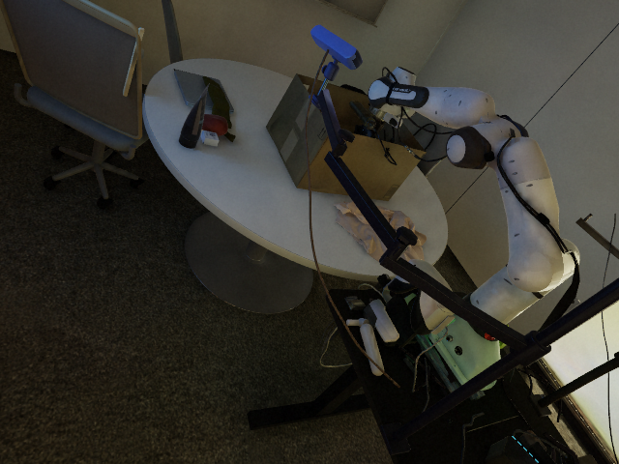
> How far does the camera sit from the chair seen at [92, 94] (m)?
I'd estimate 1.50m.
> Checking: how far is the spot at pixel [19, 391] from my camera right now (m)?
Depth: 1.27m.
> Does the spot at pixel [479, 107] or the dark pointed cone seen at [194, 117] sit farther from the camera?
The dark pointed cone seen at [194, 117], by depth.
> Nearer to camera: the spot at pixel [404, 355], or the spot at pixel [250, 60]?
Closer: the spot at pixel [404, 355]
